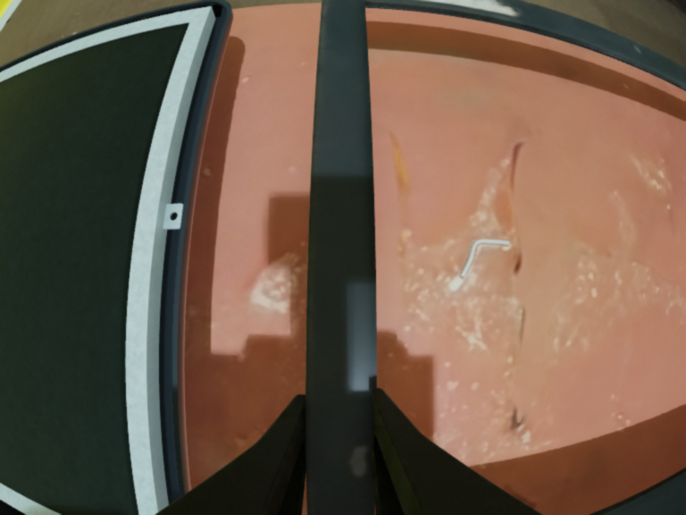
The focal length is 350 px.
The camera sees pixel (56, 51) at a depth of 13.6 cm.
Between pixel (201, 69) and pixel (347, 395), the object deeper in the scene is pixel (201, 69).
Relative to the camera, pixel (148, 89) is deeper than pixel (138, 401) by 2.7 cm.
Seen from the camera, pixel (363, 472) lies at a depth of 9.3 cm.
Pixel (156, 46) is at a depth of 13.4 cm.
